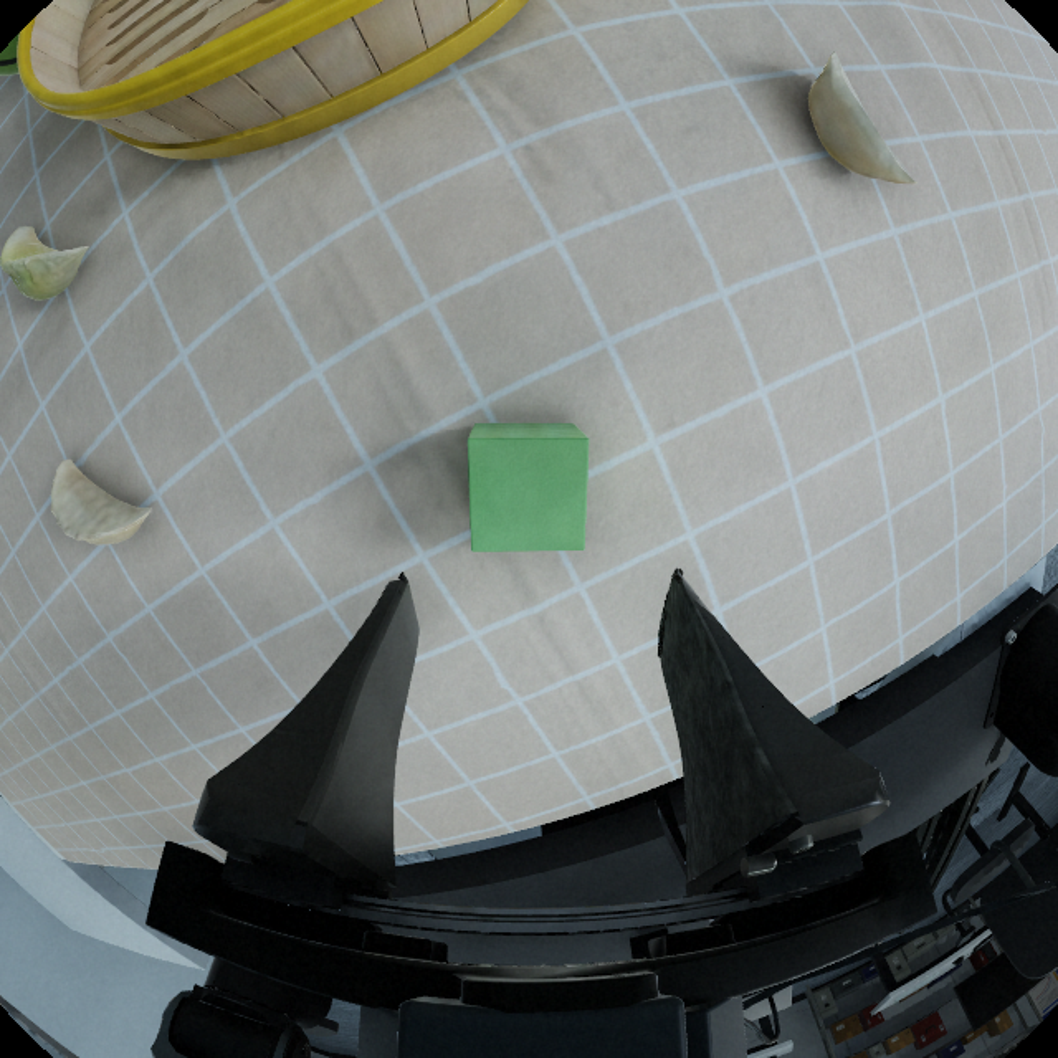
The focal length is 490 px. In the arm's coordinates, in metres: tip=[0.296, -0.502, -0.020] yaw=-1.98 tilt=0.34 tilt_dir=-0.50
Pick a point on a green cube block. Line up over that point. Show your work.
Green cube block: pixel (513, 463)
Where the gripper would land: (532, 527)
Offset right in the picture ≈ -0.007 m
Offset up in the picture ≈ 0.031 m
Picture right, in the arm's axes = (cos(yaw), sin(yaw)) = (cos(-1.98), sin(-1.98)) = (-0.398, -0.917)
Picture up, in the arm's axes = (-sin(yaw), cos(yaw)) = (0.917, -0.398)
Move = offset right × picture right + offset up × picture up = -0.007 × (-0.398, -0.917) + 0.031 × (0.917, -0.398) = (0.031, -0.006) m
Goal = tip + move = (0.296, -0.502) + (0.031, -0.006) = (0.327, -0.508) m
Length of the move = √(0.031² + (-0.006)²) = 0.032 m
Already lined up (within 0.02 m)? 0.032 ≥ 0.02, so no
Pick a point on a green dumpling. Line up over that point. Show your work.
Green dumpling: pixel (43, 273)
Where the gripper would land: (532, 527)
Offset right in the picture ≈ -0.208 m
Offset up in the picture ≈ 0.123 m
Picture right, in the arm's axes = (cos(yaw), sin(yaw)) = (cos(-1.98), sin(-1.98)) = (-0.398, -0.917)
Picture up, in the arm's axes = (-sin(yaw), cos(yaw)) = (0.917, -0.398)
Move = offset right × picture right + offset up × picture up = -0.208 × (-0.398, -0.917) + 0.123 × (0.917, -0.398) = (0.196, 0.142) m
Goal = tip + move = (0.296, -0.502) + (0.196, 0.142) = (0.492, -0.360) m
Length of the move = √(0.196² + 0.142²) = 0.242 m
Already lined up (within 0.02 m)? 0.242 ≥ 0.02, so no
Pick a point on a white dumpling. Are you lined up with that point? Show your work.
White dumpling: pixel (848, 114)
Where the gripper would land: (532, 527)
Offset right in the picture ≈ 0.116 m
Offset up in the picture ≈ 0.167 m
Picture right, in the arm's axes = (cos(yaw), sin(yaw)) = (cos(-1.98), sin(-1.98)) = (-0.398, -0.917)
Picture up, in the arm's axes = (-sin(yaw), cos(yaw)) = (0.917, -0.398)
Move = offset right × picture right + offset up × picture up = 0.116 × (-0.398, -0.917) + 0.167 × (0.917, -0.398) = (0.107, -0.173) m
Goal = tip + move = (0.296, -0.502) + (0.107, -0.173) = (0.403, -0.675) m
Length of the move = √(0.107² + (-0.173)²) = 0.203 m
Lined up (within 0.02 m)? 0.203 ≥ 0.02, so no
